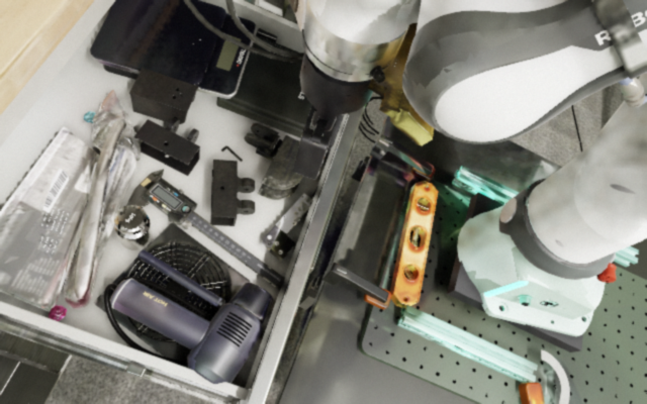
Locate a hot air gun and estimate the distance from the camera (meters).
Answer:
(221, 335), 0.494 meters

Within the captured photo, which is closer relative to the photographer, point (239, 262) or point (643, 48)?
point (643, 48)

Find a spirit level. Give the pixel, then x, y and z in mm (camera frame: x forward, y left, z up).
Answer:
[409,296], at (656, -121, -132)

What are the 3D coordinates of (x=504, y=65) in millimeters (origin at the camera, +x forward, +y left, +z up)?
(260, -101, 76)

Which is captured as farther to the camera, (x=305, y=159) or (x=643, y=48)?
(x=305, y=159)

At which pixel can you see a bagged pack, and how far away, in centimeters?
(75, 189), 55.0 centimeters

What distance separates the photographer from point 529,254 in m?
0.565

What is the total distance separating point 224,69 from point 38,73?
23.6 centimetres

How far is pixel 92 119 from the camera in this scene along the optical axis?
60.5 cm

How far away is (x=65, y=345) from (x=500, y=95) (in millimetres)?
461

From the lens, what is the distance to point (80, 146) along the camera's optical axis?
22.53 inches

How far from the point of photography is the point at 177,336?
0.498m

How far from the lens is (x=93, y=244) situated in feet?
1.696

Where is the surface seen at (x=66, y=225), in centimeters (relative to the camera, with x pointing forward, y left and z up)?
(53.1, 29.1, -2.7)

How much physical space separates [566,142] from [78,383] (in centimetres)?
195.1

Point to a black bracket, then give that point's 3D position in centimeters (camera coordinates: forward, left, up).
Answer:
(151, 133), at (59.6, 21.9, 8.7)

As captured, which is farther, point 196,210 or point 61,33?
point 196,210

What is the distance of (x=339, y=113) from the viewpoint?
1.497 ft

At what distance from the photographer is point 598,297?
2.048ft

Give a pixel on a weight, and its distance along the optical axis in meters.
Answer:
[131, 227], 0.515 meters

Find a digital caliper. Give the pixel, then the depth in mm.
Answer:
[170,201], 589 mm

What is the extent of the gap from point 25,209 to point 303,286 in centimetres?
32.4

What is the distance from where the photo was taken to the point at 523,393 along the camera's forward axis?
64.9cm
